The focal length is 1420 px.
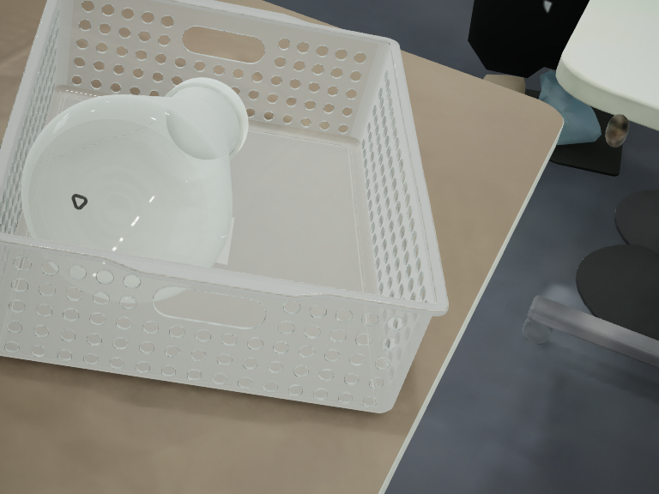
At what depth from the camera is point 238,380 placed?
2.196 feet

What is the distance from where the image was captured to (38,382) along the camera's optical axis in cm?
65.4

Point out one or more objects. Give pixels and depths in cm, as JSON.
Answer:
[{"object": "white plastic basket", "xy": [293, 313], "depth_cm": 64.5}]

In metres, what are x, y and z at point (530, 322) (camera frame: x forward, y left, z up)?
(2.385, -0.338, -0.128)

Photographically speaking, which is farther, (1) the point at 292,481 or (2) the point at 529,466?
(2) the point at 529,466

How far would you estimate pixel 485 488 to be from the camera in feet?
6.756

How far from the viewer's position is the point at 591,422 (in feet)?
7.385

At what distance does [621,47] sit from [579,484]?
1.085 metres

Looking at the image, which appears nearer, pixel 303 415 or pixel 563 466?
pixel 303 415

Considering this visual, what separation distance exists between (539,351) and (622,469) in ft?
0.944

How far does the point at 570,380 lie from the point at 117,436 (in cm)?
177.3

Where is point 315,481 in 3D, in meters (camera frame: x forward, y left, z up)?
(0.640, 0.006, -0.106)

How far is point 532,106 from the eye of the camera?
1.025m

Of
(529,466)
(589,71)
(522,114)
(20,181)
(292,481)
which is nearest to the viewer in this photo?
(292,481)

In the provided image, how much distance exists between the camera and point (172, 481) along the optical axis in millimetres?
619

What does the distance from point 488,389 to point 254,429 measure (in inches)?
64.28

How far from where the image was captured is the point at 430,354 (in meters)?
0.742

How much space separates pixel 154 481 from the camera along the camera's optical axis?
2.024 feet
